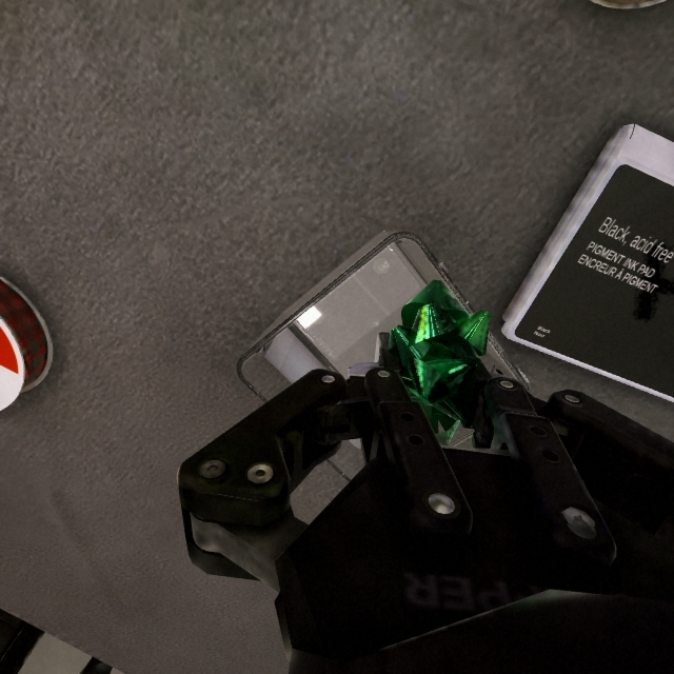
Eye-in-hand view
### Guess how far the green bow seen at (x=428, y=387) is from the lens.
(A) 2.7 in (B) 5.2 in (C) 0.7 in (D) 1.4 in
B

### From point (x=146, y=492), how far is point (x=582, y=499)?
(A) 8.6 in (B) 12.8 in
B

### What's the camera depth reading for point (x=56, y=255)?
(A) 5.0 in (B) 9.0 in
B

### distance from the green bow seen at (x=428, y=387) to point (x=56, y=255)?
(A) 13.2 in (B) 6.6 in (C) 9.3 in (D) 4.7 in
C

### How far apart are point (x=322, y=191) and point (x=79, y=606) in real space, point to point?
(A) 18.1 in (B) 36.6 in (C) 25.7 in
A

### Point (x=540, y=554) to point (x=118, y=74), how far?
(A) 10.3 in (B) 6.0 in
A

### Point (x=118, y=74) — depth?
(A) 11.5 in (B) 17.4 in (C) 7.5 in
C

